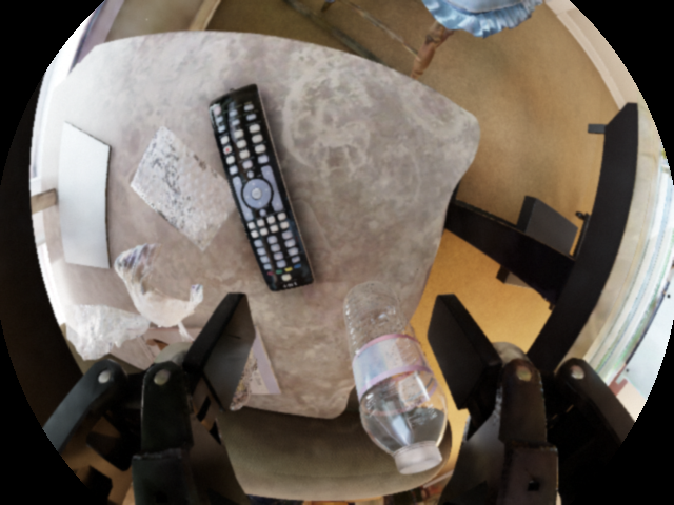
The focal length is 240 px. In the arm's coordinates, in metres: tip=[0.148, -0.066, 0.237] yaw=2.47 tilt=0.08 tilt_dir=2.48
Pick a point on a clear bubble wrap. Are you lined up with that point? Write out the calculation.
Clear bubble wrap: pixel (195, 216)
Going straight down, the gripper lands at: (326, 214)
Gap right in the picture ≈ -0.136 m
Gap up in the picture ≈ 0.008 m
Picture right, in the arm's axes = (cos(yaw), sin(yaw)) = (cos(2.47), sin(2.47)) = (-0.783, 0.622)
Picture up, in the arm's axes = (-sin(yaw), cos(yaw)) = (-0.622, -0.783)
Move = gap right × picture right + gap up × picture up = -0.136 × (-0.783, 0.622) + 0.008 × (-0.622, -0.783) = (0.102, -0.091) m
Goal = tip + move = (0.148, -0.066) + (0.102, -0.091) = (0.250, -0.157) m
Length of the move = √(0.102² + (-0.091)²) = 0.137 m
Lined up (within 0.02 m)? 0.137 ≥ 0.02, so no
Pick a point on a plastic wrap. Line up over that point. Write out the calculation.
Plastic wrap: pixel (141, 263)
Going straight down, the gripper lands at: (326, 214)
Gap right in the picture ≈ -0.203 m
Gap up in the picture ≈ -0.031 m
Picture right, in the arm's axes = (cos(yaw), sin(yaw)) = (cos(2.47), sin(2.47)) = (-0.783, 0.622)
Picture up, in the arm's axes = (-sin(yaw), cos(yaw)) = (-0.622, -0.783)
Move = gap right × picture right + gap up × picture up = -0.203 × (-0.783, 0.622) + (-0.031) × (-0.622, -0.783) = (0.178, -0.102) m
Goal = tip + move = (0.148, -0.066) + (0.178, -0.102) = (0.326, -0.168) m
Length of the move = √(0.178² + (-0.102)²) = 0.205 m
Lined up before the move (within 0.02 m)? 0.205 ≥ 0.02, so no
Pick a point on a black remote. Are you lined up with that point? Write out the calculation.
Black remote: pixel (280, 231)
Going straight down, the gripper lands at: (326, 214)
Gap right in the picture ≈ -0.043 m
Gap up in the picture ≈ -0.009 m
Picture right, in the arm's axes = (cos(yaw), sin(yaw)) = (cos(2.47), sin(2.47)) = (-0.783, 0.622)
Picture up, in the arm's axes = (-sin(yaw), cos(yaw)) = (-0.622, -0.783)
Move = gap right × picture right + gap up × picture up = -0.043 × (-0.783, 0.622) + (-0.009) × (-0.622, -0.783) = (0.039, -0.020) m
Goal = tip + move = (0.148, -0.066) + (0.039, -0.020) = (0.187, -0.086) m
Length of the move = √(0.039² + (-0.020)²) = 0.044 m
Lined up (within 0.02 m)? 0.044 ≥ 0.02, so no
